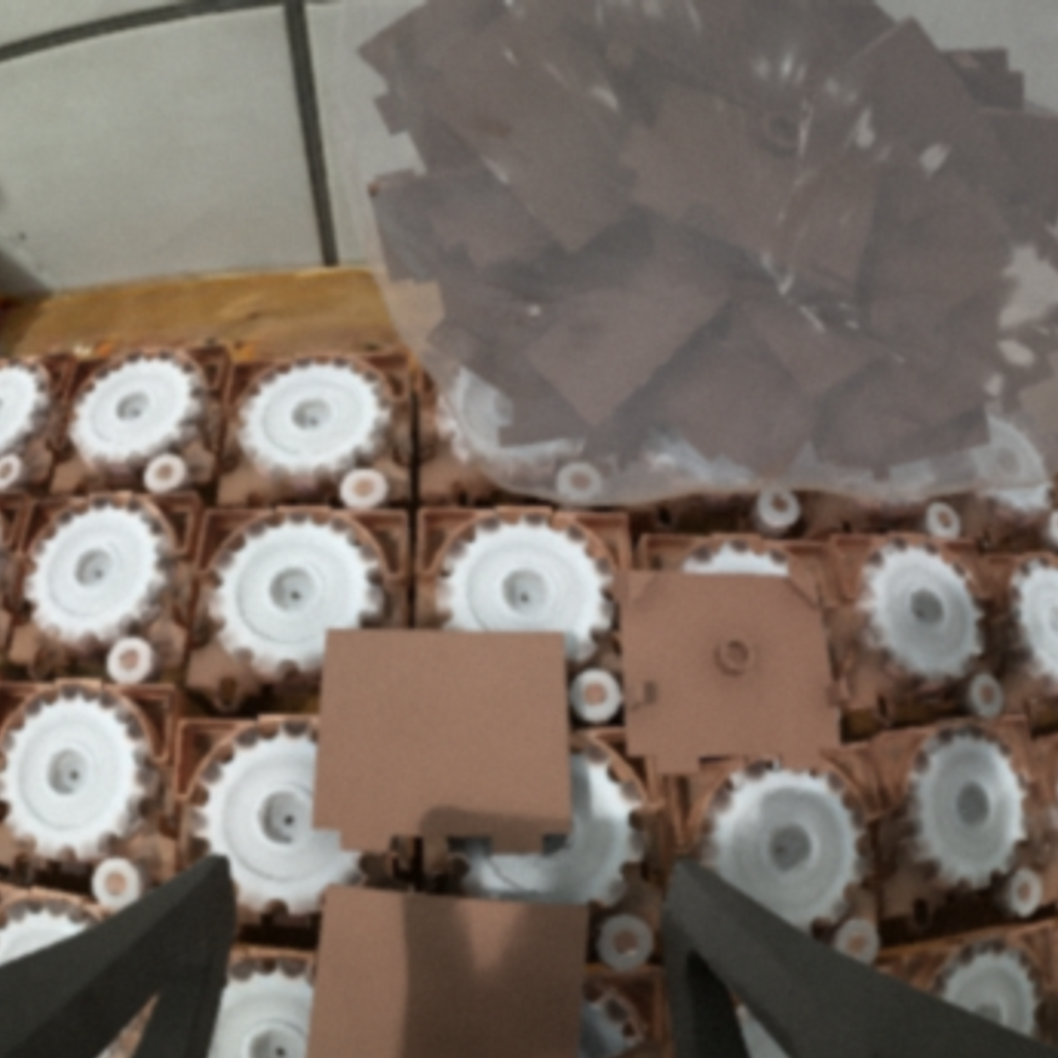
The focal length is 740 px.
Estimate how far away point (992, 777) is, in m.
0.16
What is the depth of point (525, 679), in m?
0.17
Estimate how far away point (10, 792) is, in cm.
16.6
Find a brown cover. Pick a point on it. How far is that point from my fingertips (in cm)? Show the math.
Where the fingertips would meet: pixel (449, 894), depth ≈ 10.8 cm
Brown cover: pixel (437, 749), depth ≈ 16.1 cm
Forward = object depth - fingertip depth = 16.1 - 10.8 = 5.3 cm
Right of the fingertips ≈ -0.1 cm
Down from the fingertips ≈ -1.2 cm
Distance = sqrt(forward^2 + right^2 + down^2) = sqrt(5.3^2 + (-0.1)^2 + (-1.2)^2) = 5.4 cm
